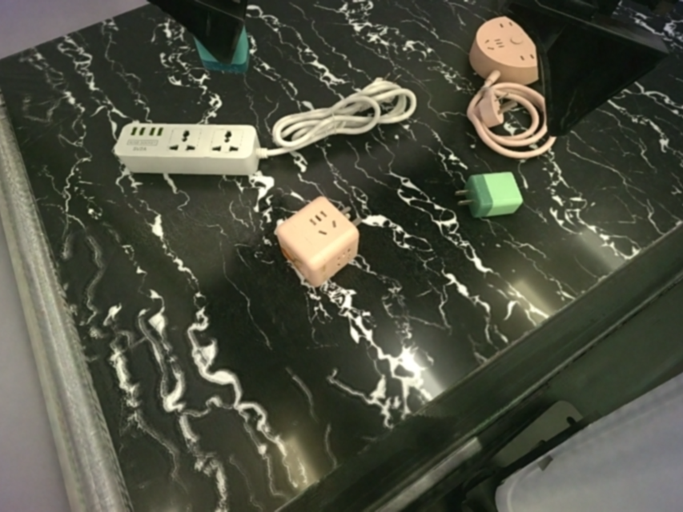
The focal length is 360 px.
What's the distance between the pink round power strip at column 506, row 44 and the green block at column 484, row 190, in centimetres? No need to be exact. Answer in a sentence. From the pink round power strip at column 506, row 44 to the green block at column 484, row 190 it is 23 cm.
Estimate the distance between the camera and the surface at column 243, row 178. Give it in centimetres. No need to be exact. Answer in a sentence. The camera depth at the surface at column 243, row 178 is 42 cm.
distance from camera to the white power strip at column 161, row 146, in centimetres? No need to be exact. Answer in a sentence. The white power strip at column 161, row 146 lies at roughly 40 cm from the camera.
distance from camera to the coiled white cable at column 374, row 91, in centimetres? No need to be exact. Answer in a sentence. Seen from the camera, the coiled white cable at column 374, row 91 lies at a depth of 42 cm.
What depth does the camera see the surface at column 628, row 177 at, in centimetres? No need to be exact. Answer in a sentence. In camera coordinates, the surface at column 628, row 177 has a depth of 42 cm.
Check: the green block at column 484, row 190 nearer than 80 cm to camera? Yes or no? yes
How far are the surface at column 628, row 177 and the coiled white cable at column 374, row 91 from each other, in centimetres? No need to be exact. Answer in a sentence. Taking depth into account, the surface at column 628, row 177 and the coiled white cable at column 374, row 91 are 30 cm apart.
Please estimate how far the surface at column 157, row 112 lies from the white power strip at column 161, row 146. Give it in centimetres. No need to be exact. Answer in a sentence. The actual distance between the surface at column 157, row 112 and the white power strip at column 161, row 146 is close to 10 cm.
